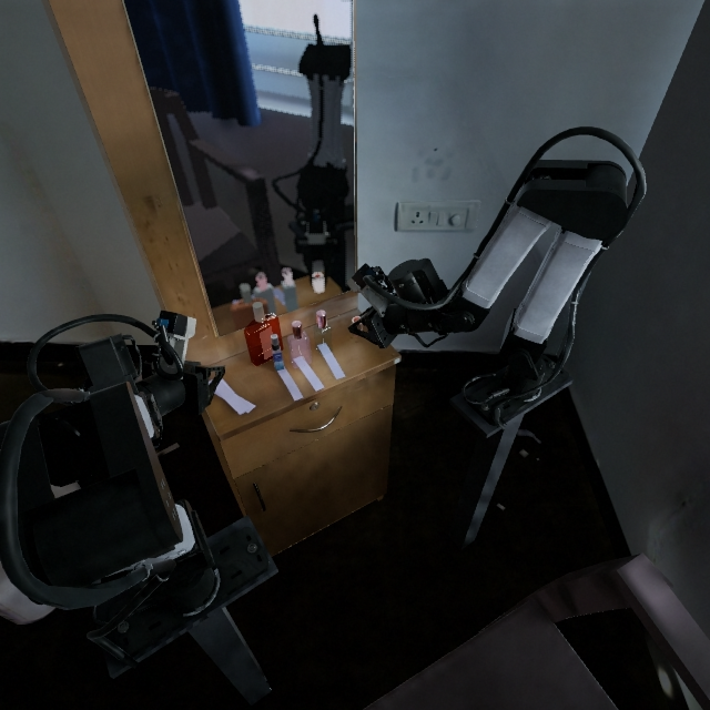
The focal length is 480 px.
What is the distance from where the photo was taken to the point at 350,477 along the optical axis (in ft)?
3.945

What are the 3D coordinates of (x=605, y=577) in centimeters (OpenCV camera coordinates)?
(34.5, 30.7, 66.7)

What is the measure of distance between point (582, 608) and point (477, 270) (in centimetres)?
53.3

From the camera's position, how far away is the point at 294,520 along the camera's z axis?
1.195 meters

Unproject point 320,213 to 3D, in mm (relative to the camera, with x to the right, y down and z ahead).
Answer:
(-62, -250, 853)

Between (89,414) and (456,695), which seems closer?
(89,414)

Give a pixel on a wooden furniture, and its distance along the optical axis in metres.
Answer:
[294,498], 1.127 metres

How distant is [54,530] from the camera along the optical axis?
0.993 feet

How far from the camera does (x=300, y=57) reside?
674mm

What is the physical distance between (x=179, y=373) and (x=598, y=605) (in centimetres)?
67.9

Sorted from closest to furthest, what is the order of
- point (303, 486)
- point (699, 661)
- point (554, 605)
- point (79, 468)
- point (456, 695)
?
point (79, 468)
point (699, 661)
point (456, 695)
point (554, 605)
point (303, 486)

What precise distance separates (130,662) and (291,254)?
2.116 ft

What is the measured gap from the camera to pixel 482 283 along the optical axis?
2.396 ft

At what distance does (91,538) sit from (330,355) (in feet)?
2.214

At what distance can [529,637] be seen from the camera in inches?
31.24

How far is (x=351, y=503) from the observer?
1.297m

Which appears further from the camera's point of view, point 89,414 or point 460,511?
point 460,511

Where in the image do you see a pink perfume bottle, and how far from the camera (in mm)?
(304, 355), 920 mm

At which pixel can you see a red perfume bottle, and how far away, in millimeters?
(255, 342), 900 millimeters

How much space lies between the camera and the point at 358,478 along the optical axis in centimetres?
123.1
